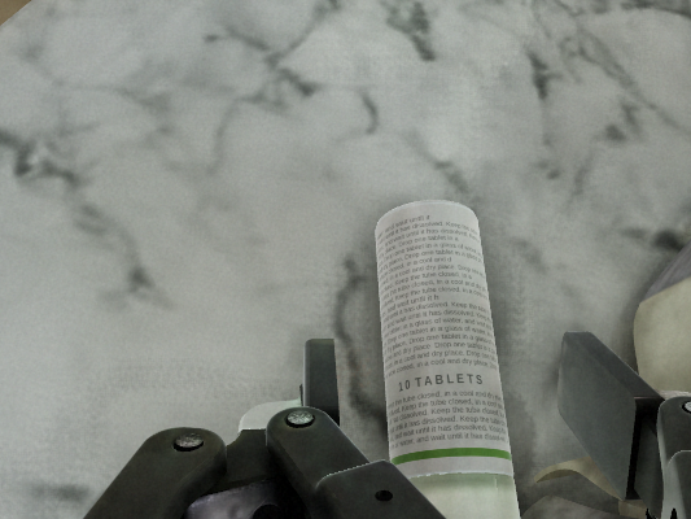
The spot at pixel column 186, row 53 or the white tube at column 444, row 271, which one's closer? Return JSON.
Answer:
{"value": "white tube at column 444, row 271"}
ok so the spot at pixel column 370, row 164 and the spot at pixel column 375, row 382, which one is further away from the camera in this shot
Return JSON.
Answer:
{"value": "spot at pixel column 370, row 164"}
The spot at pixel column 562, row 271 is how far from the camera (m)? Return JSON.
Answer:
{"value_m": 0.20}
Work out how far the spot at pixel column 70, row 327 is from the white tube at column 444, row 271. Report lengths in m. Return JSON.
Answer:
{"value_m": 0.11}
